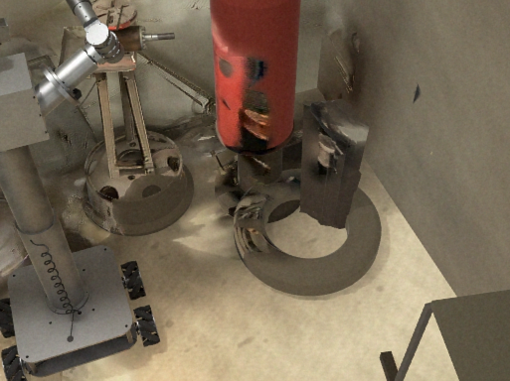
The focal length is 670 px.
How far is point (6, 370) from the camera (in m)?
2.890
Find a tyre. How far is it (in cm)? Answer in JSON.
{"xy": [276, 273], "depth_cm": 315.7}
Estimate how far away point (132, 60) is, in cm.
283.1
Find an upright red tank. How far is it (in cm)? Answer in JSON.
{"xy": [269, 84], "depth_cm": 283.0}
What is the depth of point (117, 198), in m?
3.390
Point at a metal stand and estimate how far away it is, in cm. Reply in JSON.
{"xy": [129, 111], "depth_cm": 345.9}
